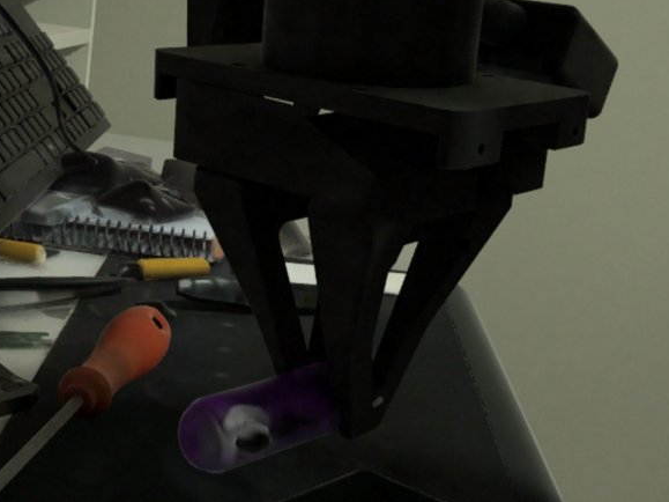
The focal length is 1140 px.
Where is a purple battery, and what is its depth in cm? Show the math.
Position in the image: (228, 433)
Edge pixels: (248, 385), (269, 455)
Span in the image = √((269 − 248)² + (455 − 385)²) = 73 px
Physical span ≈ 1.9 cm
Depth = focal length × physical span ÷ span in the image = 1140 × 1.9 ÷ 73 = 29.7 cm
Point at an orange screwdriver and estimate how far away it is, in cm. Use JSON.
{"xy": [127, 340], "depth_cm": 51.8}
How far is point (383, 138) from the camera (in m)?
0.321
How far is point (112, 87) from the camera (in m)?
1.770
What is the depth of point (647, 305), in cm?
180.7
